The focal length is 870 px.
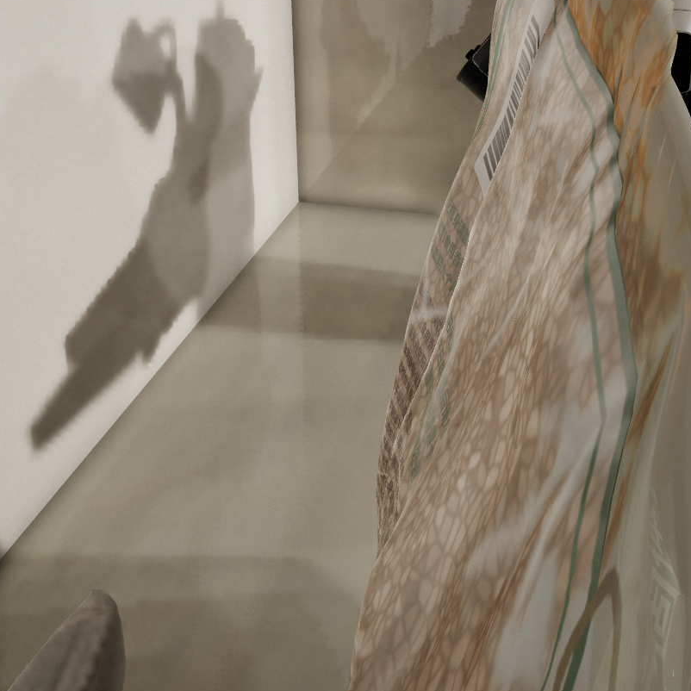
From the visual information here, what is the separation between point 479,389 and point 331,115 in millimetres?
511

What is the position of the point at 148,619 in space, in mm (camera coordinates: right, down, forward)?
(-65, 91, 296)

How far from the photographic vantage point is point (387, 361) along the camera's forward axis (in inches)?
17.12

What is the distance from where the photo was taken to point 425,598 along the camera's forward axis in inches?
3.37

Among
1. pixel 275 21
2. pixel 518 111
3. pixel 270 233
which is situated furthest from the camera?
pixel 270 233

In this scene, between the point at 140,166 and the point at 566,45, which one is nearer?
the point at 566,45

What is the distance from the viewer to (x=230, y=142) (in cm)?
48.3

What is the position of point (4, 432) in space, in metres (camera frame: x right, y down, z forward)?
(-0.120, 0.030, 0.312)

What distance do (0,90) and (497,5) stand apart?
0.181 m

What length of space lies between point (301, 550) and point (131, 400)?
12.7 centimetres

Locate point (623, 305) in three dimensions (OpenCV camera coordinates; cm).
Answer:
(1.7, -0.2, 5.2)

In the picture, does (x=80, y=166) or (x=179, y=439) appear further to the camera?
(x=179, y=439)

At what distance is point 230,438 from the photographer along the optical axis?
38.1cm

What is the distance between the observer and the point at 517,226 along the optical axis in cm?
10.6

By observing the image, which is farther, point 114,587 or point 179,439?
point 179,439

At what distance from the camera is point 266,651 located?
283 millimetres

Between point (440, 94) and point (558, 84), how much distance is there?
1.574 ft

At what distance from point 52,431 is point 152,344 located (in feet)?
0.280

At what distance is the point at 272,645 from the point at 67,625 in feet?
0.584

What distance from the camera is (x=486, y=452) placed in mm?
82

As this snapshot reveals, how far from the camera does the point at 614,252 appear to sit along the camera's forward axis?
0.057m

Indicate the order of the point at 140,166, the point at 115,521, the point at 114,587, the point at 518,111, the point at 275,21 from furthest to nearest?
the point at 275,21 > the point at 140,166 > the point at 115,521 > the point at 114,587 > the point at 518,111

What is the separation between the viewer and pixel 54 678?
0.359 ft
